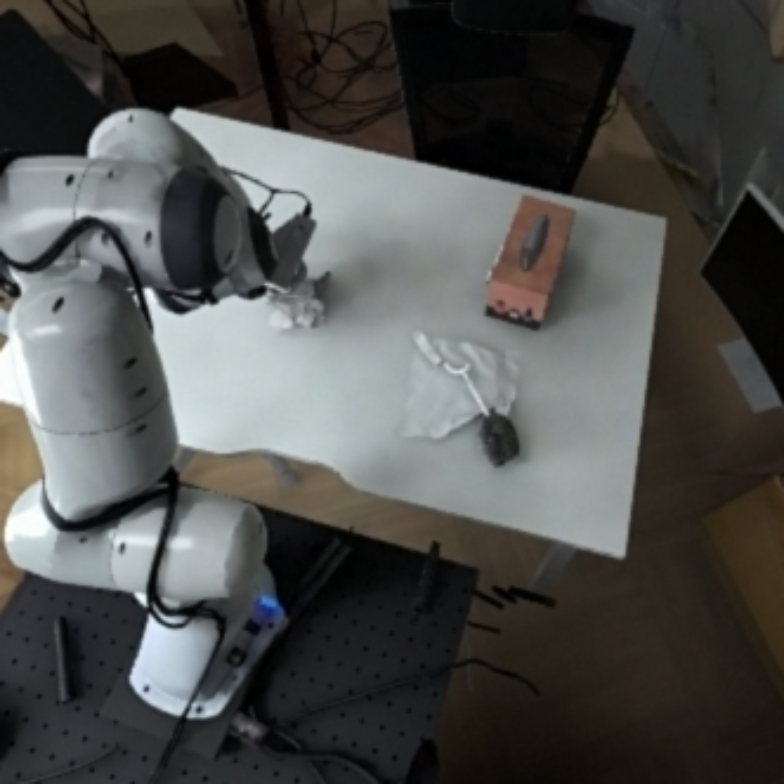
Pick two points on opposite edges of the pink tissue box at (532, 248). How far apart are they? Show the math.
True span ≈ 26.7 cm
Endpoints: (508, 323), (548, 200)
Span in the image = √((548 − 508)² + (323 − 200)²) = 129 px
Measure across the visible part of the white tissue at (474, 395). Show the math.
True span ≈ 19.9 cm
Endpoints: (408, 385), (512, 401)
Span in the image = √((512 − 408)² + (401 − 385)²) = 105 px
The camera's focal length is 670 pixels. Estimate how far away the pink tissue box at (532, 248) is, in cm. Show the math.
Distance from the camera = focal length × true span / span in the image = 670 × 26.7 / 129 = 138.7 cm
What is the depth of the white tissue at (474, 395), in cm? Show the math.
Distance from the camera = focal length × true span / span in the image = 670 × 19.9 / 105 = 127.0 cm
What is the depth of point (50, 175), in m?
0.537
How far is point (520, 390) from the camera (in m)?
1.296
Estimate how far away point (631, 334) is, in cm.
138.3
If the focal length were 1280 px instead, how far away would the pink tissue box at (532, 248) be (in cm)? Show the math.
Distance from the camera = focal length × true span / span in the image = 1280 × 26.7 / 129 = 264.9 cm
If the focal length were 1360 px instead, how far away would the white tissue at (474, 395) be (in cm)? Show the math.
Distance from the camera = focal length × true span / span in the image = 1360 × 19.9 / 105 = 257.8 cm
